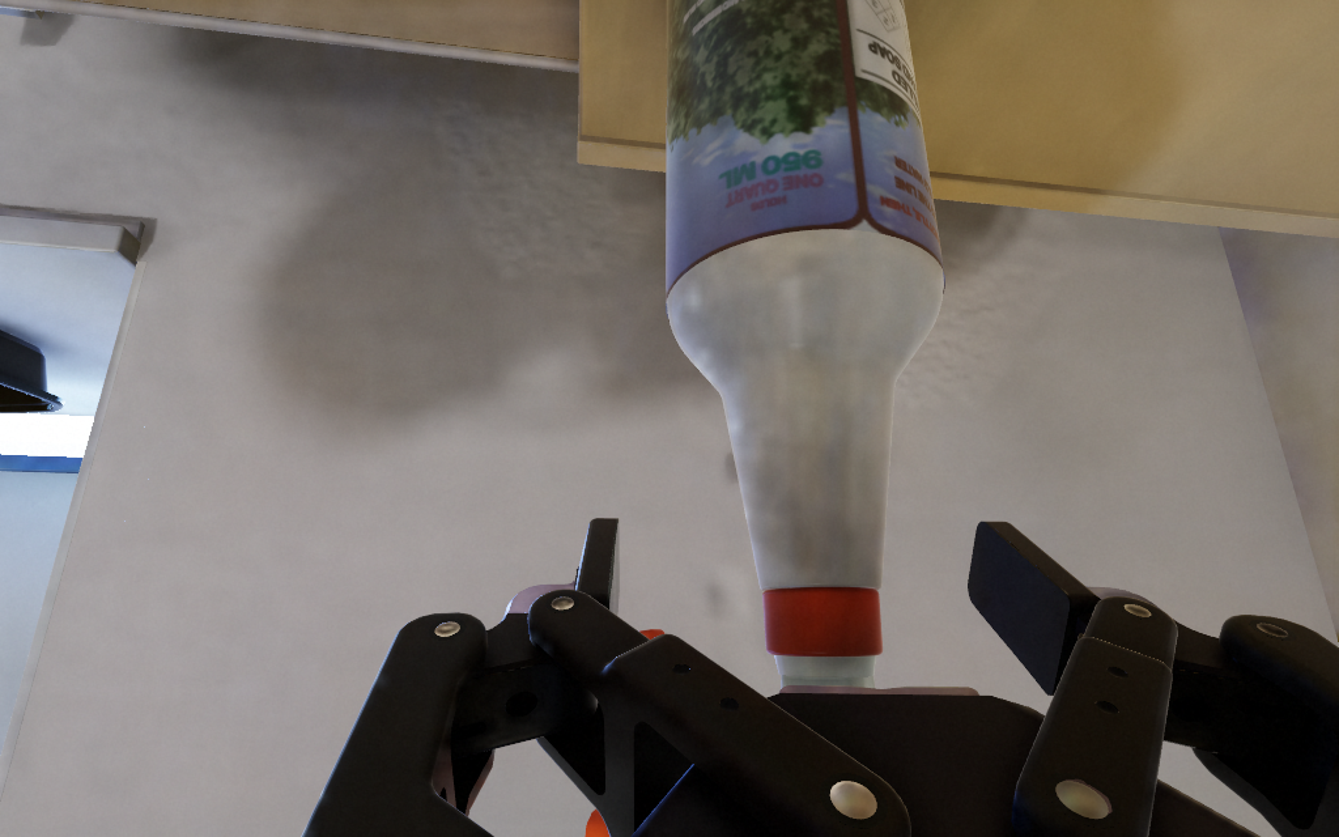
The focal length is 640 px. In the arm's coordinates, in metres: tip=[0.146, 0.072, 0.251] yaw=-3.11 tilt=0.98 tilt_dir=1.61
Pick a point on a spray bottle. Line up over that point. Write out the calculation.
Spray bottle: at (811, 360)
Where the gripper would land: above the picture
Error right in the picture ≈ 0.006 m
Error up in the picture ≈ 0.012 m, ignoring height (the point only appears below the landing spot because of the viewpoint)
Picture right, in the arm's axes = (cos(yaw), sin(yaw)) = (cos(-3.11), sin(-3.11)) = (-1.000, -0.032)
Picture up, in the arm's axes = (-sin(yaw), cos(yaw)) = (0.032, -1.000)
Move = error right × picture right + error up × picture up = 0.006 × (-1.000, -0.032) + 0.012 × (0.032, -1.000) = (-0.006, -0.012) m
Target = tip + move = (0.146, 0.072) + (-0.006, -0.012) = (0.140, 0.060) m
Length of the move = √((-0.006)² + (-0.012)²) = 0.013 m
Lined up before moving (within 0.02 m)? 0.013 < 0.02, so yes
